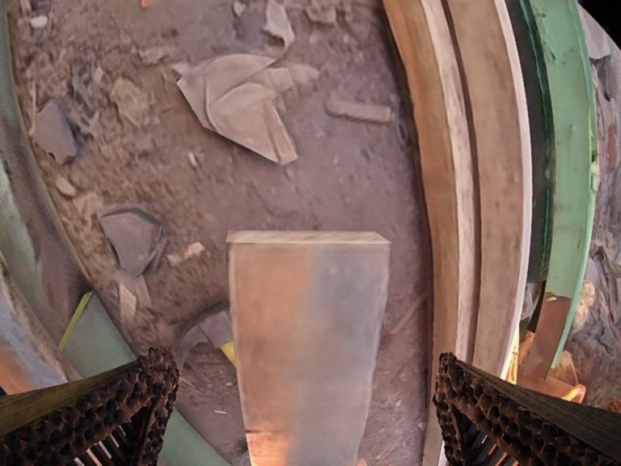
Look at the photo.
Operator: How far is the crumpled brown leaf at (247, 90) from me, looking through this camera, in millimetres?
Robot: 192 mm from the camera.
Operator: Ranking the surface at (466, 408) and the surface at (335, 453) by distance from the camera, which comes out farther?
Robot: The surface at (335, 453) is farther.
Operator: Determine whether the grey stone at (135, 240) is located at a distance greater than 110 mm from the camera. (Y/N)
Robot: Y
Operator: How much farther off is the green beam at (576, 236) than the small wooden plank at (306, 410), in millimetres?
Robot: The gap is 154 mm.
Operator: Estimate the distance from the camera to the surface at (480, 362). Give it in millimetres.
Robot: The camera is 278 mm from the surface at (480, 362).
